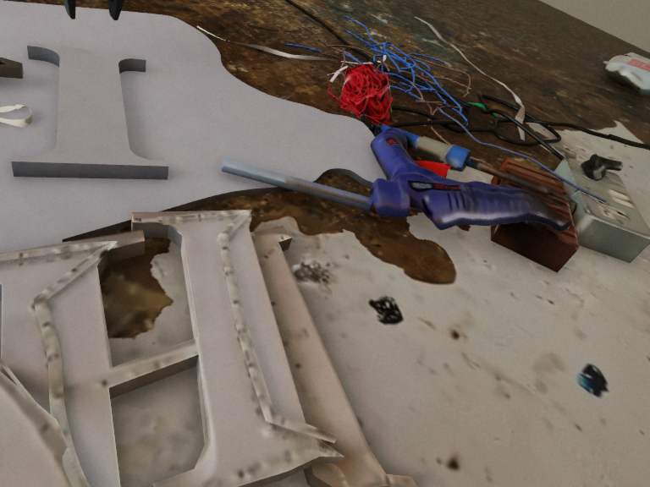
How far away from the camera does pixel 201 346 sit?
11.01 inches

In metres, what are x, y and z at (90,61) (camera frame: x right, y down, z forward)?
(-0.236, -0.184, 0.479)

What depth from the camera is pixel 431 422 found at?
31.3 cm

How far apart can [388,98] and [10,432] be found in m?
0.54

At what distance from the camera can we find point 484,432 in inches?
12.58

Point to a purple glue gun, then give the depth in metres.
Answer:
[428,191], 0.439 metres

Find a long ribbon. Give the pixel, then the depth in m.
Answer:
[520, 114], 0.752 m

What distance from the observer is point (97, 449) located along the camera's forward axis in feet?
0.74

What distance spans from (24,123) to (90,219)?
12.8cm

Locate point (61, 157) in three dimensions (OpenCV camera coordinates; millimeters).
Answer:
(-202, -66, 363)

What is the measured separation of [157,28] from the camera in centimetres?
61.4

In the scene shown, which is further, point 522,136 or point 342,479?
point 522,136

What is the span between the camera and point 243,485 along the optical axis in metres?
0.23

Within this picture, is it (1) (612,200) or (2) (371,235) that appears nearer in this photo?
(2) (371,235)

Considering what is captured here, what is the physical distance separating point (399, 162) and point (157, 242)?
249mm

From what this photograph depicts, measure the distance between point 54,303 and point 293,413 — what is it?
15.2 cm

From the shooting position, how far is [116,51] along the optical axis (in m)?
0.54

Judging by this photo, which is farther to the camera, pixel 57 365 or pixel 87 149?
pixel 87 149

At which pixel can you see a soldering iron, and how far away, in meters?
[451,156], 0.536 meters

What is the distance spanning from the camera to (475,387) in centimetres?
34.5
